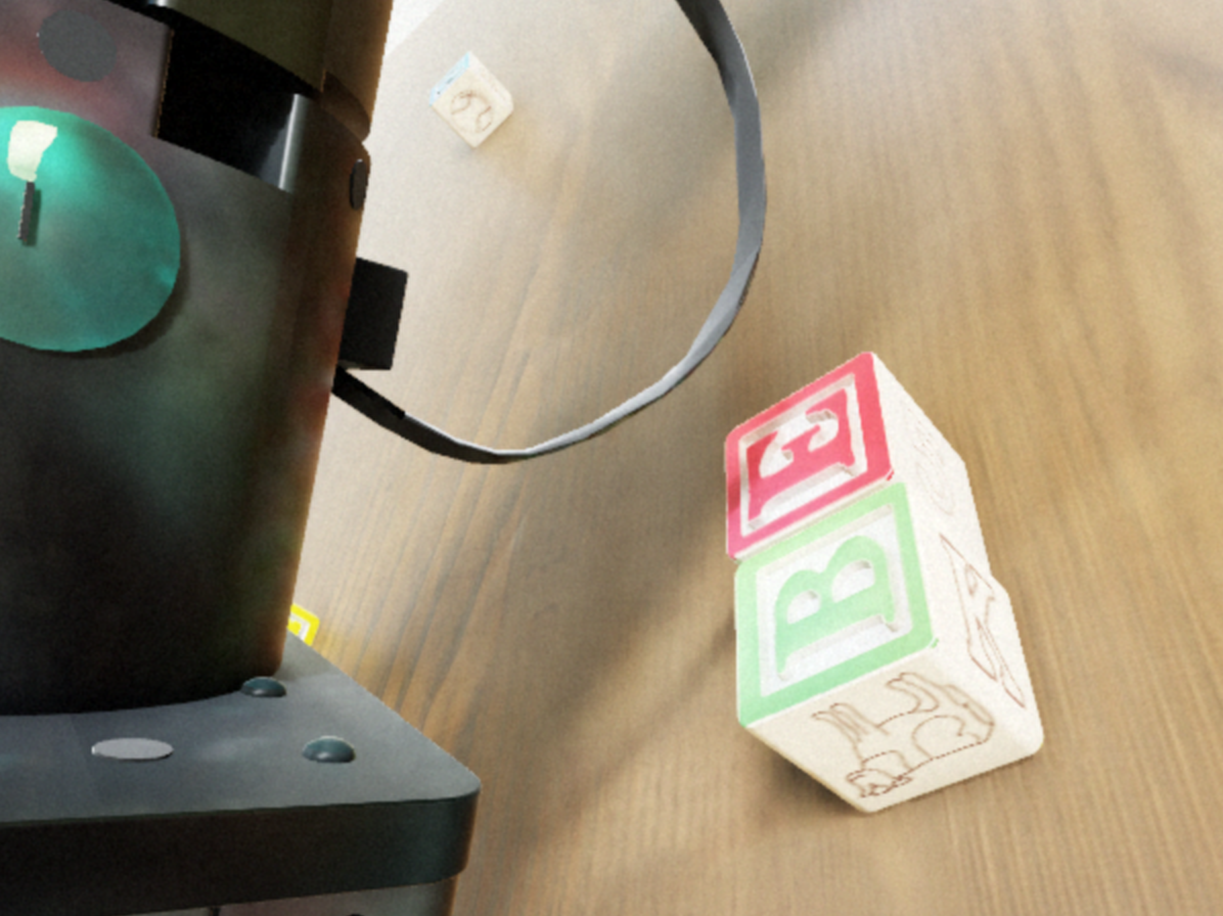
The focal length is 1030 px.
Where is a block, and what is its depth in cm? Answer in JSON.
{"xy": [855, 614], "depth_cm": 13.4}
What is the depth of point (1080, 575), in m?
0.15
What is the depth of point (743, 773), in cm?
17.4
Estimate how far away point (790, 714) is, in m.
0.13
